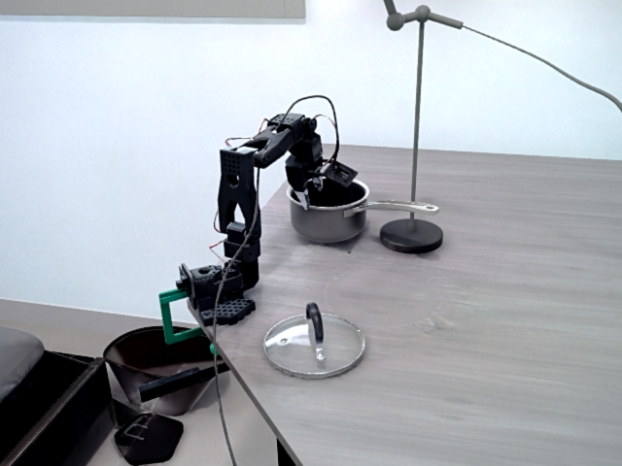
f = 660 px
The z-distance from the camera to the glass lid at (288, 347) is 0.9 m.
The direct distance between the surface at (22, 349) and the glass lid at (288, 347) works out to 1.0 m.
The surface at (490, 372) lies at roughly 0.9 m from the camera.
Measured in 3D, the distance from the surface at (238, 355) to the surface at (357, 300) is 0.2 m.
The distance of the surface at (17, 418) from the surface at (92, 351) is about 0.6 m.
The surface at (92, 351) is at a depth of 2.2 m.
